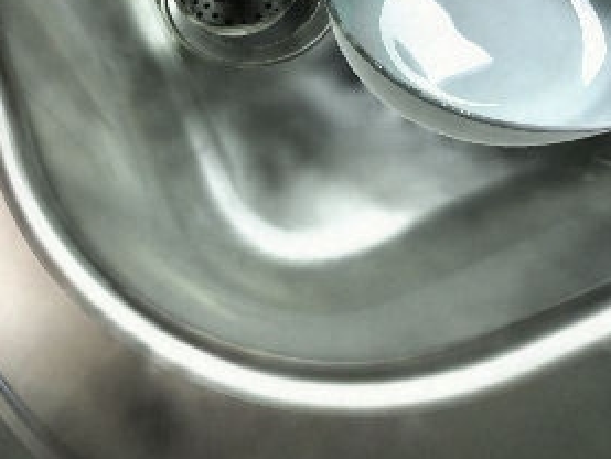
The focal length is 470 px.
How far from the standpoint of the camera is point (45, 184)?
113 millimetres

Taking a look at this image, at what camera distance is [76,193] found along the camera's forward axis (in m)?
0.130

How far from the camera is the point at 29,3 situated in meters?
0.147

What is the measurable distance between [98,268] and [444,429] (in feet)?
0.252

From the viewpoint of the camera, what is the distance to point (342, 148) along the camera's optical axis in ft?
0.876

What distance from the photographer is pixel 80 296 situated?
0.104 metres

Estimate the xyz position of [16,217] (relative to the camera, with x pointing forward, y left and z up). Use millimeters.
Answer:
(105, 70, 3)

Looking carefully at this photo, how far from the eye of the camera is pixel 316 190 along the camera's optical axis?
263mm

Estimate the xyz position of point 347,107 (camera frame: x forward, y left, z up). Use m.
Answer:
(0.271, -0.021, 0.073)

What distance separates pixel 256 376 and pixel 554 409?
54 mm

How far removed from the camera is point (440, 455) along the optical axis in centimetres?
10.6

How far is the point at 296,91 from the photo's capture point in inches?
10.69

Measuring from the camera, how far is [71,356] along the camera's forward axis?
103 millimetres

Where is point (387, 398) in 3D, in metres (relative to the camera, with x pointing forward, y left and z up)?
(0.107, -0.013, -0.029)
